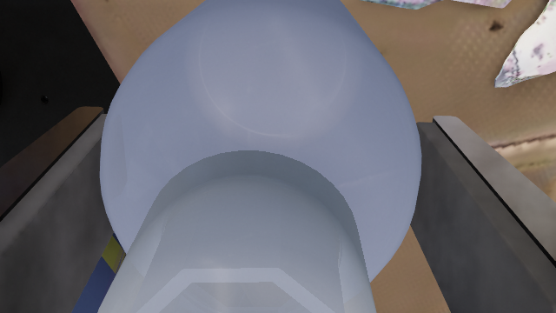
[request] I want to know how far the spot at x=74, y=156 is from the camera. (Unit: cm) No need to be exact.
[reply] Looks like 7 centimeters.
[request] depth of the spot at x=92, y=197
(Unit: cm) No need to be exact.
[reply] It's about 7 centimeters away.
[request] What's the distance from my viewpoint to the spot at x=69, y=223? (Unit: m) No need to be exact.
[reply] The spot at x=69, y=223 sits about 0.07 meters away.
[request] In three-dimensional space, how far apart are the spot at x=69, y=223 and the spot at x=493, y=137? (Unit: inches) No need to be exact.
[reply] That's roughly 7 inches.
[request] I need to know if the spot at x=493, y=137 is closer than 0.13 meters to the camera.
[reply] No.
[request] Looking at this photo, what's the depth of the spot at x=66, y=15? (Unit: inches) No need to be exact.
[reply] Roughly 25 inches from the viewpoint.
